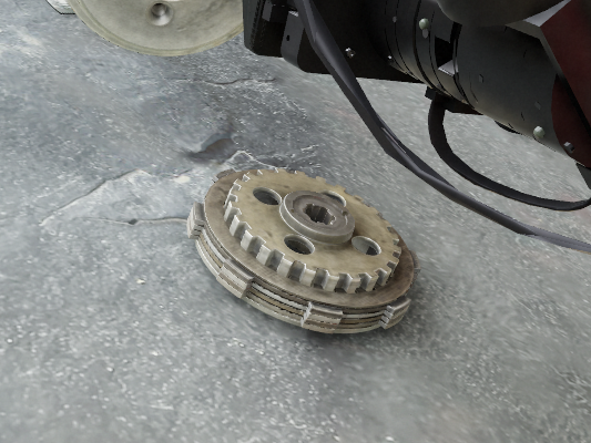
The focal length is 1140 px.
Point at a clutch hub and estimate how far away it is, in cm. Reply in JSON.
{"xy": [359, 239], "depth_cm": 56.6}
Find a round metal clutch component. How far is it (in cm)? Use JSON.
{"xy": [376, 296], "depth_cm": 54.1}
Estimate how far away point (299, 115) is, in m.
0.712
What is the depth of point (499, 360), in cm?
56.3
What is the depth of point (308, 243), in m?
0.546
